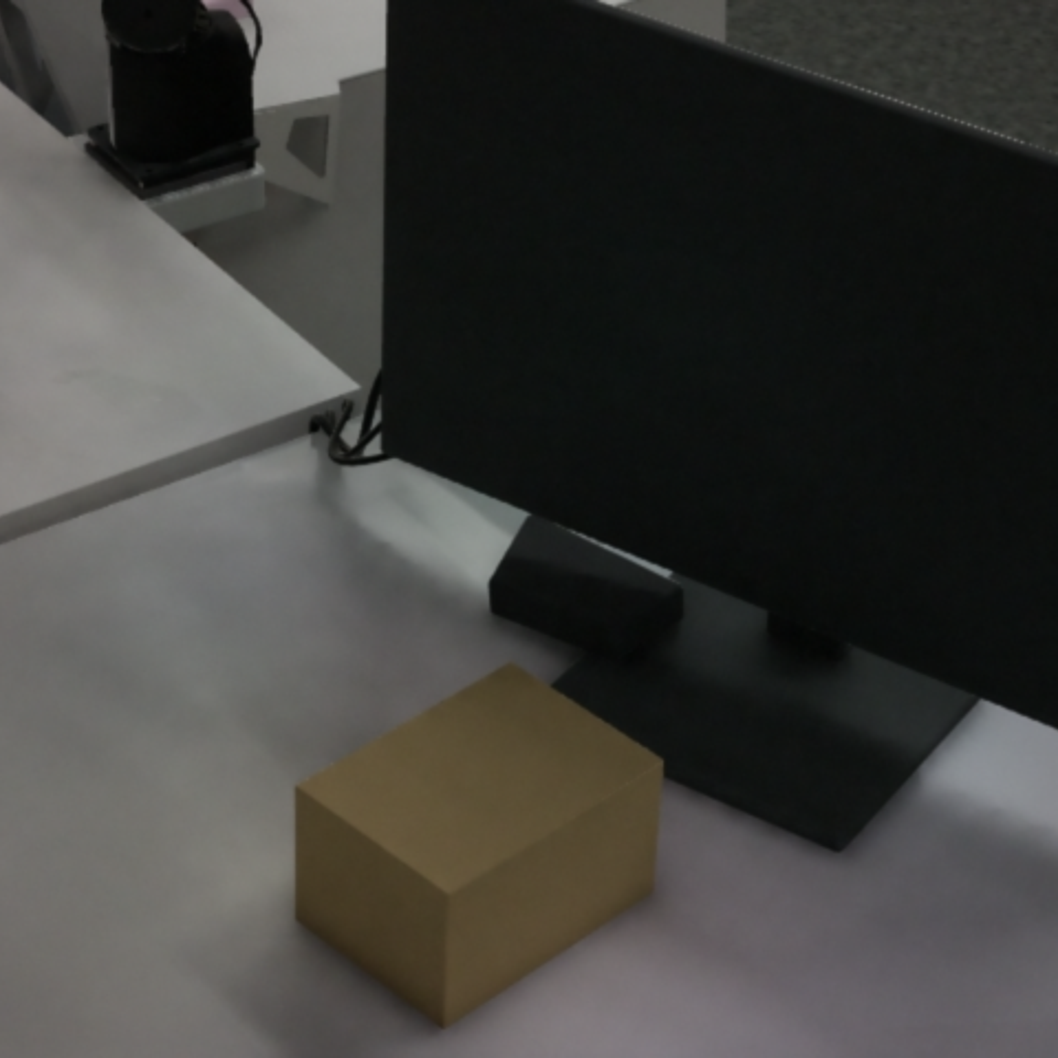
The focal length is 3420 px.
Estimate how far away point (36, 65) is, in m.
2.692
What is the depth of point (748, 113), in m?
1.722
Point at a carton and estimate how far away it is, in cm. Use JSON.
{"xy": [444, 895], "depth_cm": 162.4}
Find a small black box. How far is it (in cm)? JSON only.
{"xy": [598, 613], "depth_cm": 190.2}
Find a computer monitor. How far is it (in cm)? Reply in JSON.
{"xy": [840, 366], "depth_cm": 176.8}
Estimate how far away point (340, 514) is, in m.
2.024
